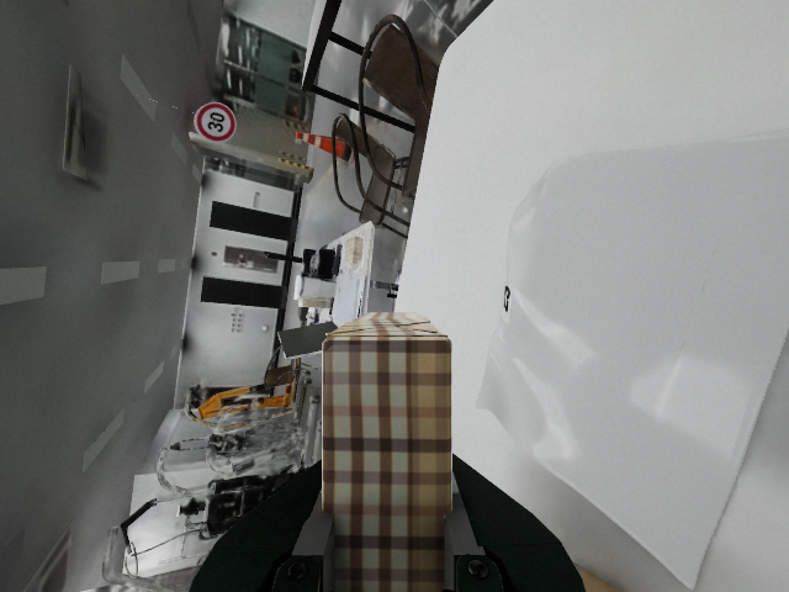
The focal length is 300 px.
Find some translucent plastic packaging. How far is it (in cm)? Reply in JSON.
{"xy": [605, 300], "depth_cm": 25.2}
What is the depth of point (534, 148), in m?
0.35
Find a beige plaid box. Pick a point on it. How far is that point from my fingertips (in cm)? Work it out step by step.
Where the fingertips would meet: pixel (390, 500), depth: about 9.2 cm
Beige plaid box: pixel (400, 489), depth: about 6.8 cm
Forward = object depth - fingertip depth = 6.8 - 9.2 = -2.4 cm
Right of the fingertips: about 0.2 cm
Down from the fingertips: about -1.9 cm
Straight-line distance = sqrt(forward^2 + right^2 + down^2) = sqrt((-2.4)^2 + 0.2^2 + (-1.9)^2) = 3.1 cm
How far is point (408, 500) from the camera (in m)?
0.07
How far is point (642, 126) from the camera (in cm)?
24.7
